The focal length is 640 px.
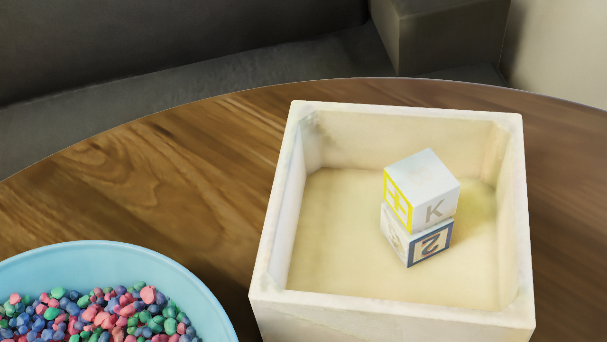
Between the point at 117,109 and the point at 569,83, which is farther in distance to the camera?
the point at 117,109

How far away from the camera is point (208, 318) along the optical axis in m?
0.308

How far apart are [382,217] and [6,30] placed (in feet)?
3.932

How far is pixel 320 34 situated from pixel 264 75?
17.1 centimetres

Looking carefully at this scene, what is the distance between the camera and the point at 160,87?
4.647 feet

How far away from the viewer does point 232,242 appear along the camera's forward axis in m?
0.400

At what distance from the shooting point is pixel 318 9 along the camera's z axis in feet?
4.666

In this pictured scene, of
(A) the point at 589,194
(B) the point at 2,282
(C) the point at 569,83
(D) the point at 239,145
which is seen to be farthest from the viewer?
(C) the point at 569,83

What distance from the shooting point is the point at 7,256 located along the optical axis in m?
0.406

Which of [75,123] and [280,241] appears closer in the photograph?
[280,241]

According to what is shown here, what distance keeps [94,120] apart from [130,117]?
0.265 feet

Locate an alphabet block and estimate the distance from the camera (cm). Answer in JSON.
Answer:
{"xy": [428, 241], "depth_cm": 35.7}

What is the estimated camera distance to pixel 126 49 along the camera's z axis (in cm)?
140.0

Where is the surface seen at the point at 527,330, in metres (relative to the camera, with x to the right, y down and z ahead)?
(0.101, 0.072, 0.289)

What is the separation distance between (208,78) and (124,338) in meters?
1.129

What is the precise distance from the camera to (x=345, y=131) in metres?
0.389

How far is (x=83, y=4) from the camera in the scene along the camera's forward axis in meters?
1.317

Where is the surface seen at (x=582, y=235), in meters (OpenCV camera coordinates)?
(0.167, 0.038, 0.384)

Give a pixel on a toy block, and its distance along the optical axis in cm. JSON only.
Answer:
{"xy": [405, 191], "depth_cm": 33.2}
